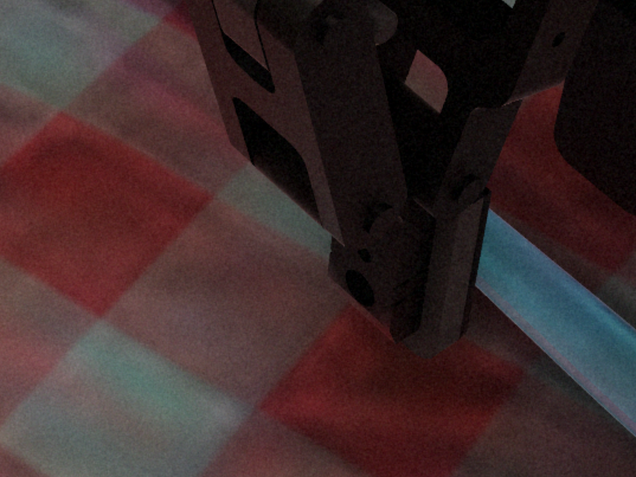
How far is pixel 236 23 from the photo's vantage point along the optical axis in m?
0.367

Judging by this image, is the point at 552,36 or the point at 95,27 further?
the point at 95,27

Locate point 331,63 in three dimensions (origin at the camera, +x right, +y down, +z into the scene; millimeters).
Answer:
(2, -22, 364)

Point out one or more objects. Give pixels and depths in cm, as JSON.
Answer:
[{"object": "light blue toothbrush", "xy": [591, 352], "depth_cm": 45.2}]

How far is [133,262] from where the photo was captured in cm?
46.7

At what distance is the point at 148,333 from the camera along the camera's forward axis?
458 millimetres

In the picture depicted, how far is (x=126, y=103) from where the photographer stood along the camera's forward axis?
0.490 metres

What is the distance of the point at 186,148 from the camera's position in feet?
1.589

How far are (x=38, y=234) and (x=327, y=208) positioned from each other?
3.52 inches

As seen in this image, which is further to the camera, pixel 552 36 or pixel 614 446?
pixel 614 446

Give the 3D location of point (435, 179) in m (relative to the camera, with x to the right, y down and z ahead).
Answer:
(0.017, -0.008, 0.408)

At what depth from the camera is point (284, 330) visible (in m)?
0.461

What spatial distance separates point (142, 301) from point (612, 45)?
85 mm

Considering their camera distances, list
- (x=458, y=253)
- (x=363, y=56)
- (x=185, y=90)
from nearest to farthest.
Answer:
(x=363, y=56), (x=458, y=253), (x=185, y=90)

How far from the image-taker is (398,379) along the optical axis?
45.7 centimetres

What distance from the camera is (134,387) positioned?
0.451 meters

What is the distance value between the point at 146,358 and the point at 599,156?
3.21 inches

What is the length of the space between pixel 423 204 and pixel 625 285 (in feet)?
0.237
